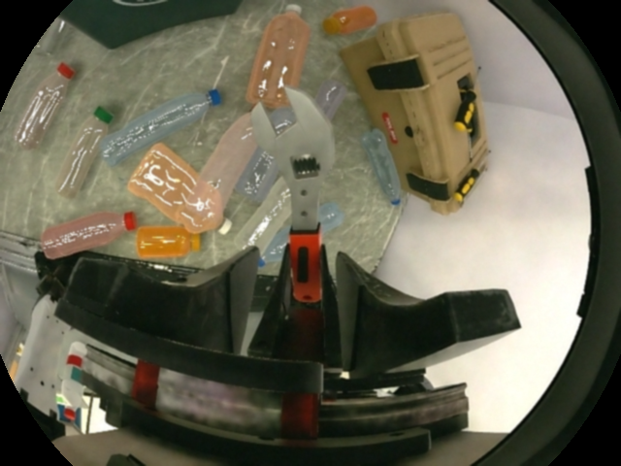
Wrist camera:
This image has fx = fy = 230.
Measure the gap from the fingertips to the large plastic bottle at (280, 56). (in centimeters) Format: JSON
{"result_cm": 34}
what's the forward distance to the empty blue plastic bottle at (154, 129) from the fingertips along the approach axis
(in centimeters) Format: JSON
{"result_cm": 21}
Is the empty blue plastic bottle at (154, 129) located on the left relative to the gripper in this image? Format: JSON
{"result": true}
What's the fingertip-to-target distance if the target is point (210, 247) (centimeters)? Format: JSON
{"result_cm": 37}
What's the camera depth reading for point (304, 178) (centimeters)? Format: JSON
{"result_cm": 18}
